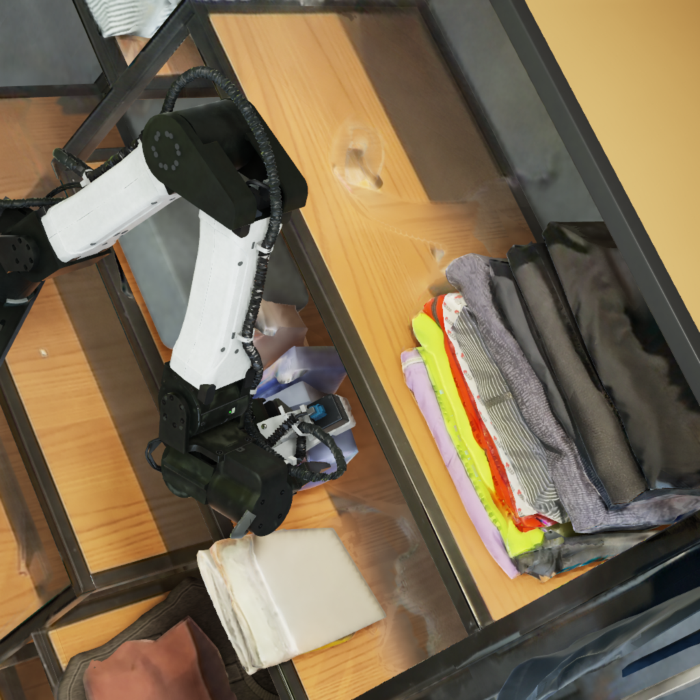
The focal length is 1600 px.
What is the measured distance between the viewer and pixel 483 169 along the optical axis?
176.6 cm

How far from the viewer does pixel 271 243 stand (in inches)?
54.35

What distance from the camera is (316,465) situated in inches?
64.35

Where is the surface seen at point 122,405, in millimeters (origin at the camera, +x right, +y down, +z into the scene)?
(-297, 72, 2085)

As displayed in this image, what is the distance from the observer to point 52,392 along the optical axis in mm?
2034

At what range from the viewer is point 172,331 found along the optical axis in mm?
1755

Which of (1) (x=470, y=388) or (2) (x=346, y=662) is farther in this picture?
(2) (x=346, y=662)

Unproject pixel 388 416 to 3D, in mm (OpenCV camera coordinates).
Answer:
(36, 63, 1509)

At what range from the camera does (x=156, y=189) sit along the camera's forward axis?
1.425 metres

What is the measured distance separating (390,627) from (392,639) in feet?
0.044

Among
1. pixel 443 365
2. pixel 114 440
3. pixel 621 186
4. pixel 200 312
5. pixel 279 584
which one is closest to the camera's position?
pixel 621 186

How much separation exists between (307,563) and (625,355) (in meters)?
0.449

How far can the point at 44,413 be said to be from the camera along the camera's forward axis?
201.2cm

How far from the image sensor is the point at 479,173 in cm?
175.9

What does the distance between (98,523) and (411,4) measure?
2.409ft

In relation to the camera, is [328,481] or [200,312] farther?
[328,481]

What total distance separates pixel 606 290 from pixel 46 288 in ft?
2.980
